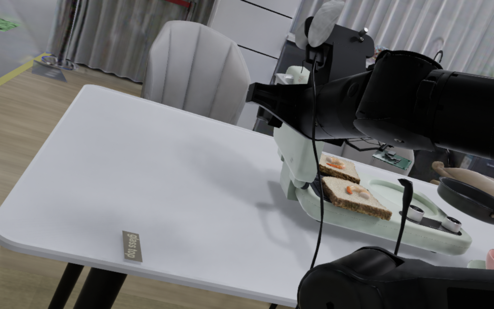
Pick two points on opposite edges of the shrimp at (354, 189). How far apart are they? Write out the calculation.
Physical size ≈ 4.4 cm
Edges: (346, 187), (370, 195)
Size in pixels = sqrt((370 - 346)^2 + (195 - 187)^2) = 25 px
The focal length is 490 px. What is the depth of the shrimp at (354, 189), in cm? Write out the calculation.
Distance from the camera = focal length * physical size / size in pixels = 490 * 4.4 / 25 = 86.2 cm
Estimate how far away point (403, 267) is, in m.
0.39
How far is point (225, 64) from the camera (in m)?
2.18
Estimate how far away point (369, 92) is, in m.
0.38
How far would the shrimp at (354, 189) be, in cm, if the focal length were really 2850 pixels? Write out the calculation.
Distance from the camera = focal length * physical size / size in pixels = 2850 * 4.4 / 25 = 501.6 cm
